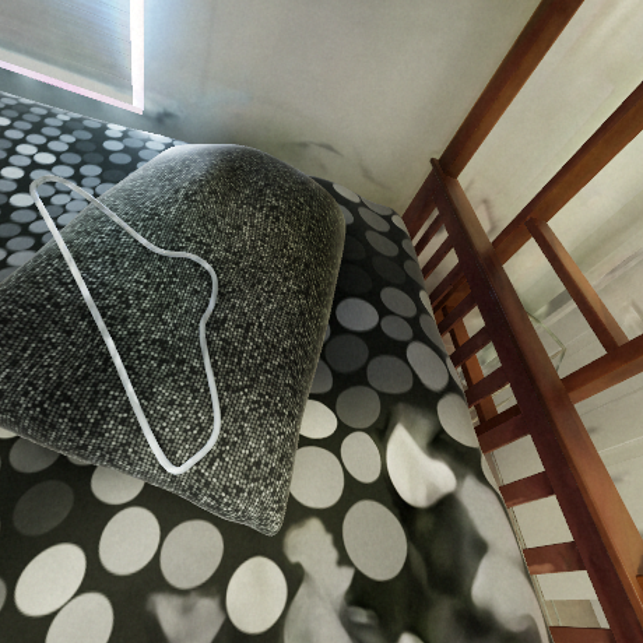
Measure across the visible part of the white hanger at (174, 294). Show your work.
Actual size ≈ 15.2 cm
Opposite edges: (99, 330), (216, 275)
Size in pixels = √((216 - 99)² + (330 - 275)²) = 129 px
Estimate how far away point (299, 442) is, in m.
0.523
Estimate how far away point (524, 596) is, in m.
0.463
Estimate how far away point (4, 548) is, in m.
0.370
